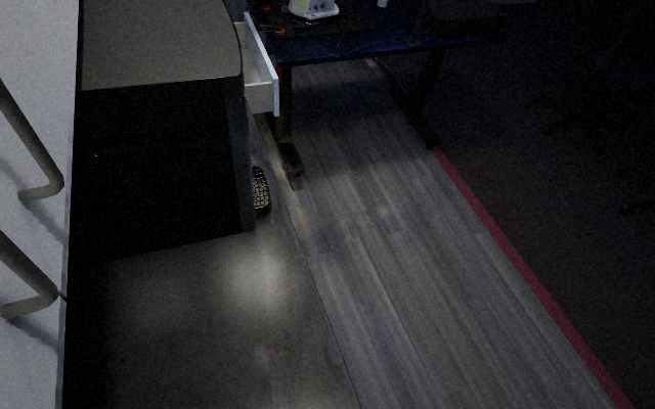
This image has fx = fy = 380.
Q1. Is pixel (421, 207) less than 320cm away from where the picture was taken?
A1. Yes.

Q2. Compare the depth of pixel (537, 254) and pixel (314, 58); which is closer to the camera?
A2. pixel (314, 58)

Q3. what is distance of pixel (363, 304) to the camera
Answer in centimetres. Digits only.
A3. 172

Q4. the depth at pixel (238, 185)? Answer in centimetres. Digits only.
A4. 74

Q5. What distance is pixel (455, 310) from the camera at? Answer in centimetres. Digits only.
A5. 175

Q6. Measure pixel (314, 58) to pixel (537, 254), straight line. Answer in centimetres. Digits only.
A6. 153

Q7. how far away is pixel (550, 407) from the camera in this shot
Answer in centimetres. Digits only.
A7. 154

